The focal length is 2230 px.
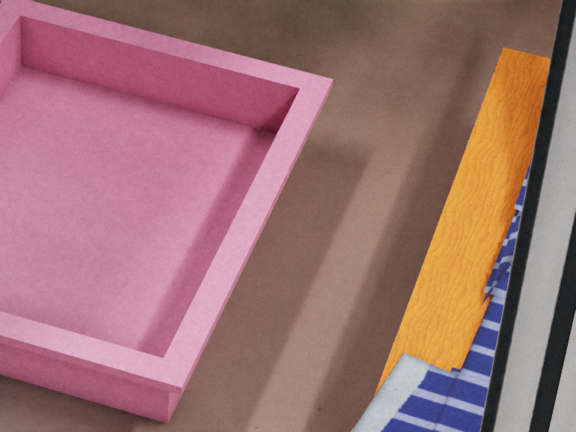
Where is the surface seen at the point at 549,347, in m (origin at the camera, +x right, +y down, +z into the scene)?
(0.105, 0.053, 0.900)

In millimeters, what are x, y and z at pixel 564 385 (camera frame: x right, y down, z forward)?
(113, 69, 908)

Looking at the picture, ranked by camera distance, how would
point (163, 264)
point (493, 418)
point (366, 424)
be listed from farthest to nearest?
1. point (163, 264)
2. point (366, 424)
3. point (493, 418)

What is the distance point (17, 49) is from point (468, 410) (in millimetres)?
566

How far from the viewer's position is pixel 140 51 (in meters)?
1.859

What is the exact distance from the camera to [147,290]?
1.731 metres

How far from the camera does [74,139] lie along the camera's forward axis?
6.072 feet

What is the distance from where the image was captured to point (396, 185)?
6.045ft

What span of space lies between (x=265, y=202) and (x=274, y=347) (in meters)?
0.115

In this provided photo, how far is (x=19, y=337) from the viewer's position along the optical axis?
1.611 metres

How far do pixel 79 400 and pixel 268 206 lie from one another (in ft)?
0.700

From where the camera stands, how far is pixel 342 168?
185.3cm

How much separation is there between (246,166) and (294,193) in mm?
47

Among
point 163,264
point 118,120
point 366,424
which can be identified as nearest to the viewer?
point 366,424

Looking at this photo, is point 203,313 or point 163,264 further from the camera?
point 163,264

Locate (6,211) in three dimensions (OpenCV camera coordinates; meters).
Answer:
(-0.225, -0.004, 1.784)

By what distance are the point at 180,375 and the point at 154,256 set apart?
0.186 m

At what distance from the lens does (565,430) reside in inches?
36.41

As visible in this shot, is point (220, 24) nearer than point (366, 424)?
No

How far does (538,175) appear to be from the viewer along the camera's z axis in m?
0.833

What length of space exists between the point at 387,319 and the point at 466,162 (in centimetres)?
13.8

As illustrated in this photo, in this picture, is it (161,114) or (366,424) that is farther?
(161,114)

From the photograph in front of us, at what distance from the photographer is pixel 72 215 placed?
1.785 metres
